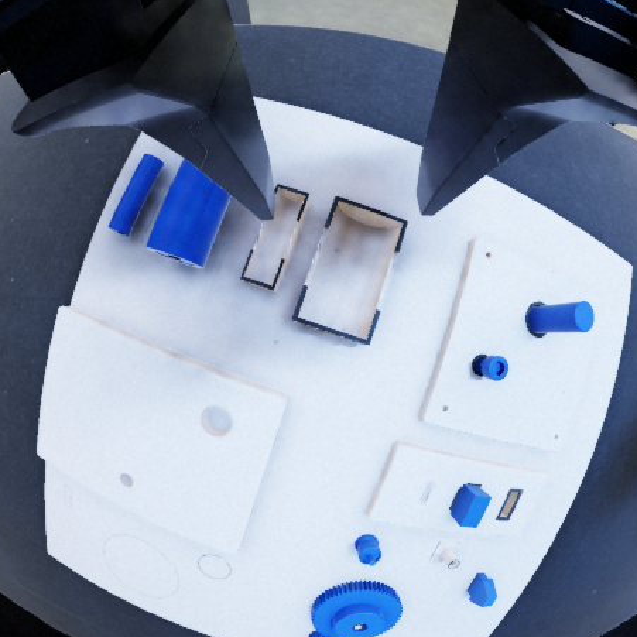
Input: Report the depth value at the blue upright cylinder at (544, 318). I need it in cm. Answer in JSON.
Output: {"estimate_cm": 15.6}
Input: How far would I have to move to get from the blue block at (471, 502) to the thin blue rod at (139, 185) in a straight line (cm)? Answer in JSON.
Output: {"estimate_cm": 25.9}
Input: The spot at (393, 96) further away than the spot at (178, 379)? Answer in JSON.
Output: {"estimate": true}
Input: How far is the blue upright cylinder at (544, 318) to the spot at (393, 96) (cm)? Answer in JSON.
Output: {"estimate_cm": 17.4}
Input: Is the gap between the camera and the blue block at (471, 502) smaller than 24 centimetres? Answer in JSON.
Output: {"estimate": true}
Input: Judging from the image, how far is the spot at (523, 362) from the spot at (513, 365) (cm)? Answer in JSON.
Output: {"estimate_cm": 0.8}
